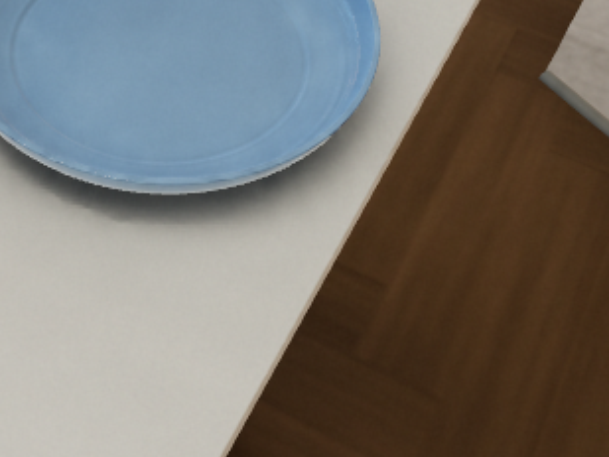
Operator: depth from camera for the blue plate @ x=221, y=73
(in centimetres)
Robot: The camera sees the blue plate @ x=221, y=73 at a depth of 43.1 cm.
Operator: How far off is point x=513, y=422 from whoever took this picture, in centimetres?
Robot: The image puts point x=513, y=422 at a depth of 122.1 cm.
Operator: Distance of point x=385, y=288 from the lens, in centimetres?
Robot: In camera coordinates, point x=385, y=288 has a depth of 130.4 cm.
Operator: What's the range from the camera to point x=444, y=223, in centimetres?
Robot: In camera coordinates, point x=444, y=223 has a depth of 138.5 cm.
